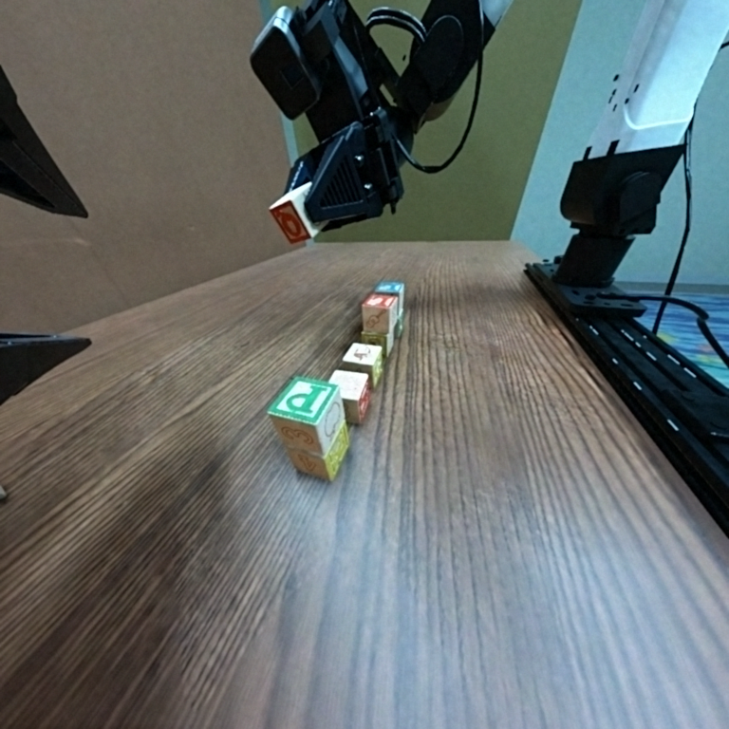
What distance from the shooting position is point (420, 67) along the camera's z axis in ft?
0.643

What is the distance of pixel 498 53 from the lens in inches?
21.67

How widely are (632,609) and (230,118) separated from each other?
3.236 feet

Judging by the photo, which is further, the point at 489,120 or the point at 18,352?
the point at 489,120

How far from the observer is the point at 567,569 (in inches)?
4.15

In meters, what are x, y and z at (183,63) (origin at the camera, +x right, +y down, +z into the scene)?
(-0.378, -0.630, 0.455)

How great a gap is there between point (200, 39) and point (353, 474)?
0.920 meters

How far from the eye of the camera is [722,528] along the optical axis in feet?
0.370

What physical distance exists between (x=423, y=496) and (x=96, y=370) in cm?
39.6

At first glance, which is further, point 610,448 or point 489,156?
point 489,156

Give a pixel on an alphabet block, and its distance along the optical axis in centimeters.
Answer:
(300, 221), 17.4 centimeters

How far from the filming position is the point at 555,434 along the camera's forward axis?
6.41 inches

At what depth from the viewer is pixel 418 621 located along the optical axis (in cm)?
9.5

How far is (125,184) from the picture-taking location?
1.327 feet

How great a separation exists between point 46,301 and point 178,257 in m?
0.227

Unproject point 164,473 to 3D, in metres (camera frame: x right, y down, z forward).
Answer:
(-0.144, 0.078, 0.157)

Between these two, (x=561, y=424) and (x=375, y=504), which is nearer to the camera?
(x=375, y=504)

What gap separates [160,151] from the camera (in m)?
0.443
